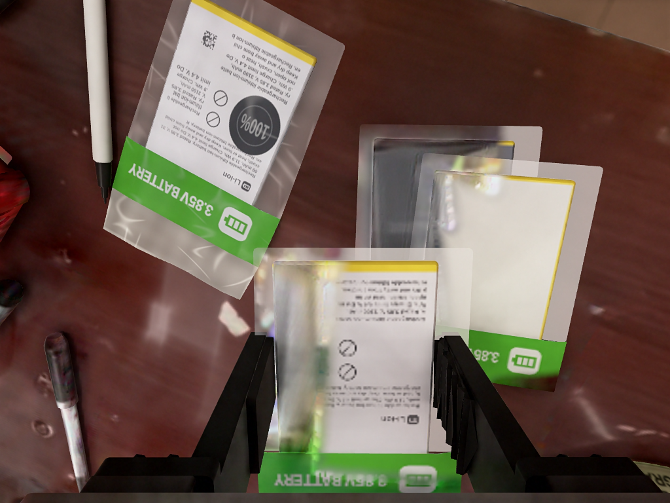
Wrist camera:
Along the viewing direction, how far away is the white marker pen @ (x=97, y=36)? Close to 0.232m.
Along the viewing direction, how far away is the battery package @ (x=210, y=118)? Close to 0.238m.
Along the viewing direction, how far away is the pen @ (x=64, y=392)? Close to 0.312m.
which way to nudge the arm for the battery package @ (x=210, y=118), left or right Hmm, left.
